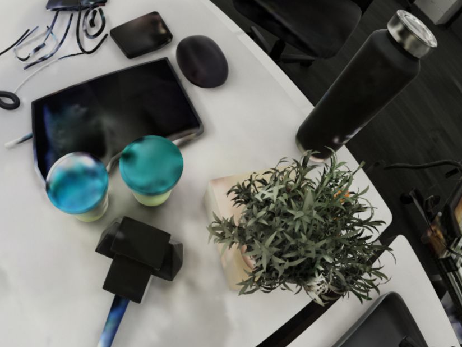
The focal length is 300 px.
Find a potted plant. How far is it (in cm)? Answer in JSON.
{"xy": [281, 245], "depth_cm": 22.8}
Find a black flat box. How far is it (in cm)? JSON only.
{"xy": [128, 38], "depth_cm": 45.0}
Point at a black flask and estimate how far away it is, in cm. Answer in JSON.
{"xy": [341, 108], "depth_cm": 33.9}
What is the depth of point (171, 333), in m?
0.344
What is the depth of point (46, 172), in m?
0.362
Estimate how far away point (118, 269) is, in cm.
31.3
